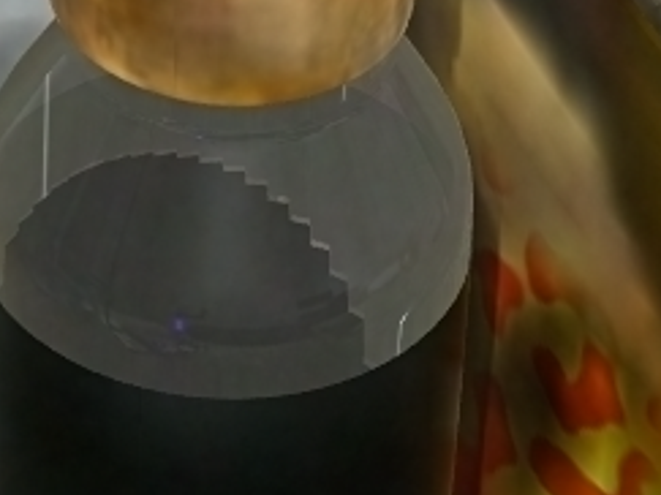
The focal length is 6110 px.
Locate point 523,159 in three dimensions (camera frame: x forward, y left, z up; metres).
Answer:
(0.900, -0.028, 0.013)

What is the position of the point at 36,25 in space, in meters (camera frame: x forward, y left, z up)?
(0.987, 0.047, 0.036)

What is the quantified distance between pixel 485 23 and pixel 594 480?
0.070m

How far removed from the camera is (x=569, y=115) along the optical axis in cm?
88.4

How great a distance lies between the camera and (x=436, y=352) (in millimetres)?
864

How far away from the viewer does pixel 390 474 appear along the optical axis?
0.870 m

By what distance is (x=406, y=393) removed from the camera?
86.2cm

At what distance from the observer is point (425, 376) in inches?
34.02

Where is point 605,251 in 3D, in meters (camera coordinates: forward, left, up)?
(0.883, -0.040, -0.001)

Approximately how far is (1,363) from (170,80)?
6.2 centimetres

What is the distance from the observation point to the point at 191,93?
0.824 meters

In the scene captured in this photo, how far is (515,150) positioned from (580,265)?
0.073ft

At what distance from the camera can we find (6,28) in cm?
98.4

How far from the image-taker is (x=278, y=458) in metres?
0.855

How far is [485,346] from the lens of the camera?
3.041ft
